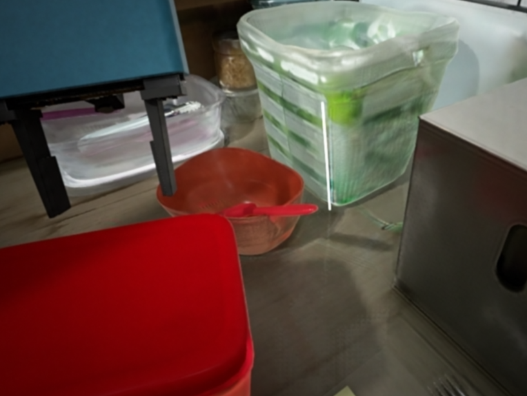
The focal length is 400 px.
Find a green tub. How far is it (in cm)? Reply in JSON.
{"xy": [338, 156], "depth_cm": 39.4}
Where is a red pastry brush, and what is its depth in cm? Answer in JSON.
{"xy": [251, 208], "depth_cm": 38.0}
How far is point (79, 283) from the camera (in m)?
0.217
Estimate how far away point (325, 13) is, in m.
0.502
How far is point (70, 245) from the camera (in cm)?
24.1
